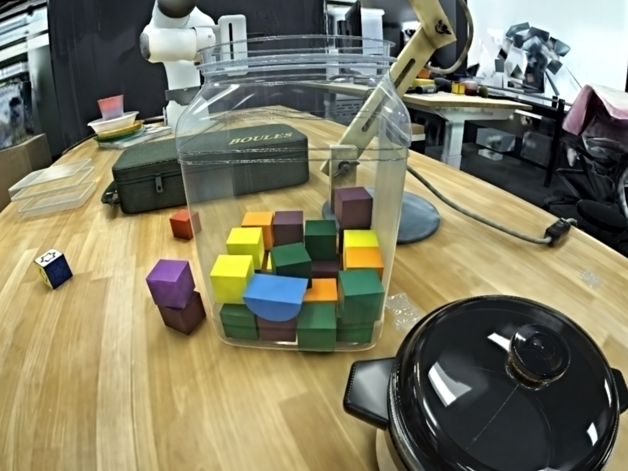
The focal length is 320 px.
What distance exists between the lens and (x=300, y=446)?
5.96 inches

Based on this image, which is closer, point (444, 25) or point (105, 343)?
point (105, 343)

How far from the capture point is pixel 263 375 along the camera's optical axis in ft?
0.641

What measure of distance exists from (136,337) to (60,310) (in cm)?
10.2

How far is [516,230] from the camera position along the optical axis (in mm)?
349

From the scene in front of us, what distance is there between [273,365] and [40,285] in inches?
11.08

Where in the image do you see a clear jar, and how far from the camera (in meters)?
(310, 191), 0.148 meters

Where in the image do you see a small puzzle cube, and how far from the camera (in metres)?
(58,273), 0.257 metres

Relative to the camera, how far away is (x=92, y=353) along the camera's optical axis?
19.5 cm

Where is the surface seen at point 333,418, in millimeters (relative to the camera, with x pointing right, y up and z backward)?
(12, -109, -167)

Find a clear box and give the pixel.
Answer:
[48,185]

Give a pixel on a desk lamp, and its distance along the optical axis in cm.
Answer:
[436,32], 28.5 cm

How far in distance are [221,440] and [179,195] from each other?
34.3 cm

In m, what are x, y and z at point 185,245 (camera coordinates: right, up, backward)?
(-0.144, -0.013, -0.335)

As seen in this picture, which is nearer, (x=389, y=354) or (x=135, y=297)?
(x=389, y=354)

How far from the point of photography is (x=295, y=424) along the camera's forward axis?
0.164 m

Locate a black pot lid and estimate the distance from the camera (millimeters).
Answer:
(526, 383), 98 millimeters

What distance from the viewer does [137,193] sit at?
0.389 meters

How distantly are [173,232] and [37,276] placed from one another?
0.185 metres

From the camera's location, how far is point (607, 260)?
277 mm

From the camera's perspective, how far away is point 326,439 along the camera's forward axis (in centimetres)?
15.5

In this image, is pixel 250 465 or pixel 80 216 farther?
pixel 80 216
